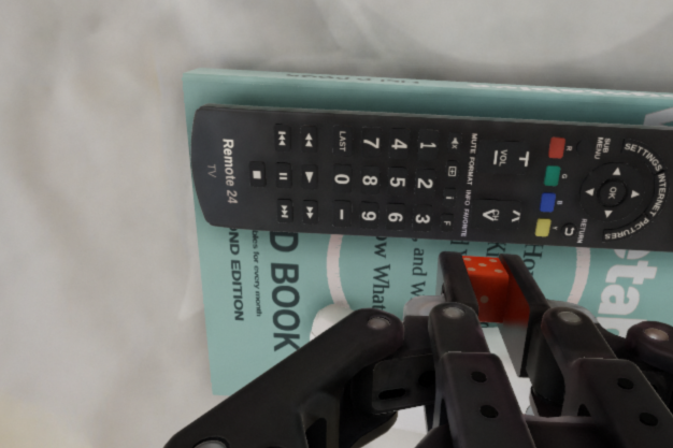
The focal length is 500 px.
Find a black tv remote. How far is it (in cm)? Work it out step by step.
Pixel: (406, 169)
Endpoints: (470, 241), (476, 117)
Apparent span = √((476 - 470)² + (241 - 117)²) = 124 px
Real span ≈ 5.0 cm
Depth = focal length × real span / apparent span = 500 × 5.0 / 124 = 20.2 cm
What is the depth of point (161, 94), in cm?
23.0
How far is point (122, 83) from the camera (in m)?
0.230
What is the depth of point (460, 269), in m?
0.150
